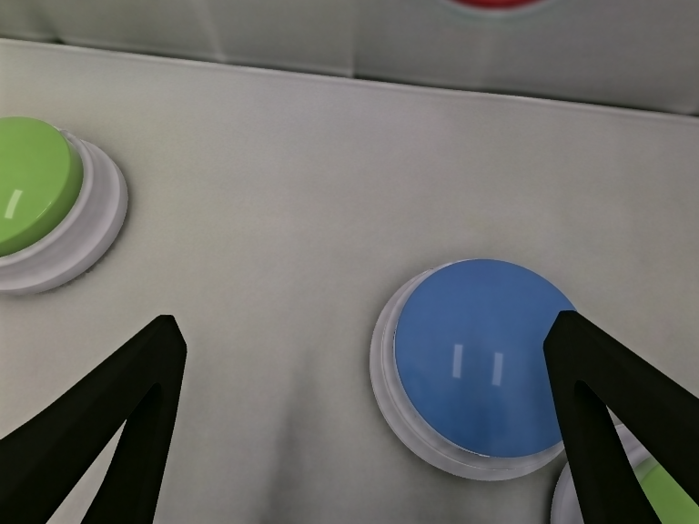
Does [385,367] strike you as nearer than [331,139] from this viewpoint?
Yes

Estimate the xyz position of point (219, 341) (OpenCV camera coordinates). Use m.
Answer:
(-0.059, 0.036, 0.188)

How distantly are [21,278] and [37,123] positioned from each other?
7.3 centimetres

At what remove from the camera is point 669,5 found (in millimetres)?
185

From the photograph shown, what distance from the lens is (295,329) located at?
18.9cm

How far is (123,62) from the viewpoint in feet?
0.846

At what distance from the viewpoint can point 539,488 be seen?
161mm

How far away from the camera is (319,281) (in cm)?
19.7

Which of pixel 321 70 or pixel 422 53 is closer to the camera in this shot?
pixel 422 53

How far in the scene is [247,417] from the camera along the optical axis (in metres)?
0.175

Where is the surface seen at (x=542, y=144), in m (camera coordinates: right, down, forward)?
(0.104, -0.063, 0.223)

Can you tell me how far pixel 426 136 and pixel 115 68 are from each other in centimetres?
19.5

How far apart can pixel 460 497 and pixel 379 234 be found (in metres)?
0.117

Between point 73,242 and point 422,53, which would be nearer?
point 73,242

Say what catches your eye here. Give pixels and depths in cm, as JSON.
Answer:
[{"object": "round button", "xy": [496, 313], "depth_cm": 14.4}]

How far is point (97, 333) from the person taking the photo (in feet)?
0.627

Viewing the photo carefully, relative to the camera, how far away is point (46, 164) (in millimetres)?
182

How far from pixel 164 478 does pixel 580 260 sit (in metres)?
0.205
